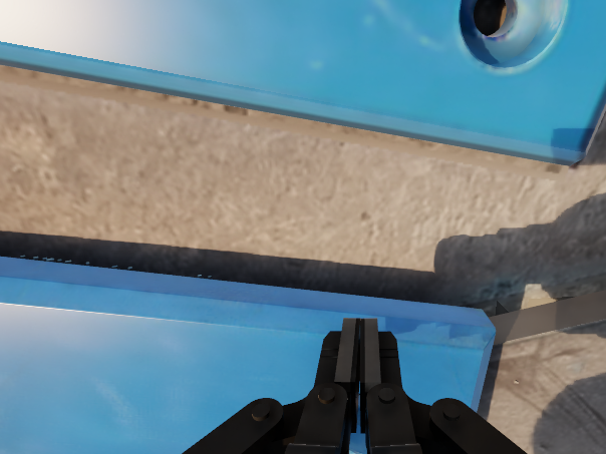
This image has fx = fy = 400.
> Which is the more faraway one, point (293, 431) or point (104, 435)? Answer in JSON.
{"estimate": "point (104, 435)"}
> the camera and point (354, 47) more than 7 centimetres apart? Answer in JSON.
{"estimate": true}
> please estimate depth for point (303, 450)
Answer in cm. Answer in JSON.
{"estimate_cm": 9.8}
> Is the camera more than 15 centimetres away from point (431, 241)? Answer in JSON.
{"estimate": true}
